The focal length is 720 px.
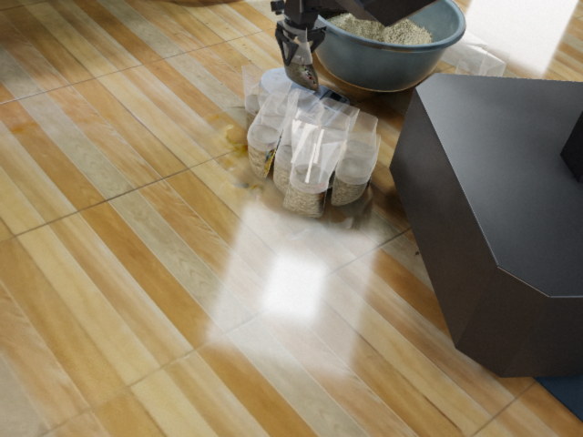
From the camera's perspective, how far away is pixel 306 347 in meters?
1.247

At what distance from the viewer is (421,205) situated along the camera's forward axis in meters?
1.399

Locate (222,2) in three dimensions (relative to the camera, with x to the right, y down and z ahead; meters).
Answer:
(-0.200, -0.630, 2.111)

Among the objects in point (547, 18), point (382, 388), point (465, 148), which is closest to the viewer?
point (382, 388)

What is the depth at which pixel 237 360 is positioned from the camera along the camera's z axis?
1.204 m

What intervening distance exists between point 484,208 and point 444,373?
0.295 meters

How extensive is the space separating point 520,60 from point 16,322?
5.255 ft

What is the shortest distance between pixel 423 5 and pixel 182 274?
25.47 inches

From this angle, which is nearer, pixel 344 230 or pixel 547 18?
pixel 344 230

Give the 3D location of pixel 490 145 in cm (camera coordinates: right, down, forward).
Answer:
(36.7, -13.5, 133.5)

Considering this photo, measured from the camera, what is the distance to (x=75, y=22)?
6.245ft

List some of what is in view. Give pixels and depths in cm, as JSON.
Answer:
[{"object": "filled translucent bag", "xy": [297, 74], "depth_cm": 170.4}]

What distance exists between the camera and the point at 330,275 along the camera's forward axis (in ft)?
4.528

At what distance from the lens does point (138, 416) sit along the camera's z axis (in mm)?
1102

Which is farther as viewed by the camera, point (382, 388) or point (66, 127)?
point (66, 127)

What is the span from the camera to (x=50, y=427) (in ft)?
3.502

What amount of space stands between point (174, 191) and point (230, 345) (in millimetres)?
398

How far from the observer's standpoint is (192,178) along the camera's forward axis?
152.1 centimetres
